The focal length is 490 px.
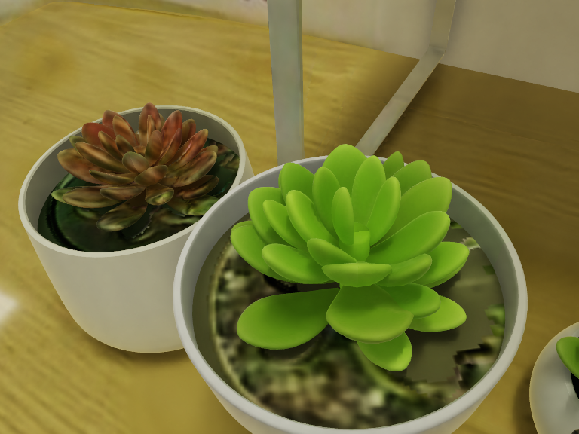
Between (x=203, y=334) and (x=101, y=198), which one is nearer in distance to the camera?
(x=203, y=334)

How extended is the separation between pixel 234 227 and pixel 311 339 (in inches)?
1.48

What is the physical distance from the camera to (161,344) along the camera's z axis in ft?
0.652

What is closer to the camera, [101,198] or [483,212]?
[483,212]

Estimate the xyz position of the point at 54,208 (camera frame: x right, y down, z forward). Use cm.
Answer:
(-10.0, -0.4, 20.8)

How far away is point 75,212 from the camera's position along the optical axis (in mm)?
205

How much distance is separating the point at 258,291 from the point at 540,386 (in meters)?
0.100

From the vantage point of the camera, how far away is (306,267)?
11.7 centimetres

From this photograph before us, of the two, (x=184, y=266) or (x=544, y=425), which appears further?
(x=544, y=425)

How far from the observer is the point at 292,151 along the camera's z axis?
0.204 meters

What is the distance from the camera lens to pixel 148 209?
203 millimetres

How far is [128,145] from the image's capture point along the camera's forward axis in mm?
183

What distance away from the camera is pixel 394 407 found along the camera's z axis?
0.115 meters

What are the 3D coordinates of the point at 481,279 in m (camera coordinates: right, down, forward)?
(0.054, 0.018, 0.138)

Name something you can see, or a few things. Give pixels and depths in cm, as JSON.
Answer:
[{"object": "bright green succulent", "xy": [393, 285], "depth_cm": 10.9}]

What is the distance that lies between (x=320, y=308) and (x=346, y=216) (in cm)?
3.3

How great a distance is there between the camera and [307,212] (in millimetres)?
118

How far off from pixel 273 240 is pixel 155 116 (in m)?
0.100
